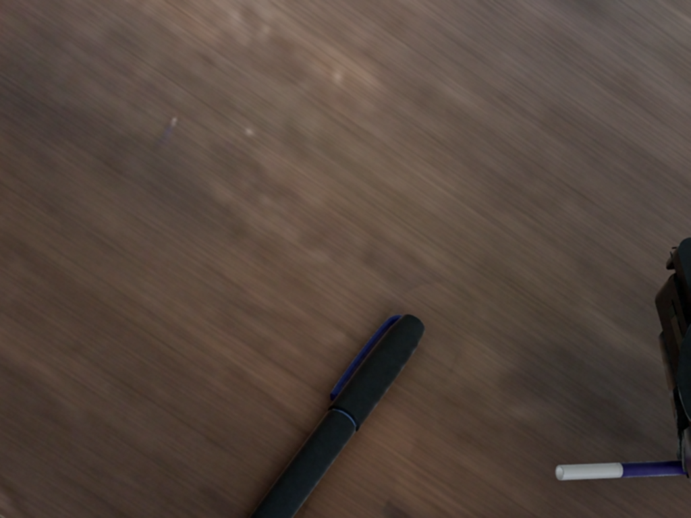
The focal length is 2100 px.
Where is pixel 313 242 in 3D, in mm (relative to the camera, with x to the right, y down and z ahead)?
(-12, -6, 802)

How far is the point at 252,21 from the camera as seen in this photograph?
0.833 meters

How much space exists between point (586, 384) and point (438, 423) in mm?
72

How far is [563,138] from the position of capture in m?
0.877

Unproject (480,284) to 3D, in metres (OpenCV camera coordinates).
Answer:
(0.053, 0.010, 0.828)

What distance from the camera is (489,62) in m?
0.877

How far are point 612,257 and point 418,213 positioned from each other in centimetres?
8.9

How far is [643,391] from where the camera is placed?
841 millimetres

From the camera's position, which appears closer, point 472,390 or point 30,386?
point 30,386

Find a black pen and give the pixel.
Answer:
(281, 497)

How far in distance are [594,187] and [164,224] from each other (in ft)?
0.646

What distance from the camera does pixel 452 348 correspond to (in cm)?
81.0

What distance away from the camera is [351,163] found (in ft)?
2.707

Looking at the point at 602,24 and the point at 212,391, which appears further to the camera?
the point at 602,24

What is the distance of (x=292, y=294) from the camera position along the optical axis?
789mm

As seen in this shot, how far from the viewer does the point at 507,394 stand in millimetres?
812

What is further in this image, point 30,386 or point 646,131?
point 646,131

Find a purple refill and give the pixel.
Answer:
(658, 466)

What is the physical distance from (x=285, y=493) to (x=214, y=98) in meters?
0.164
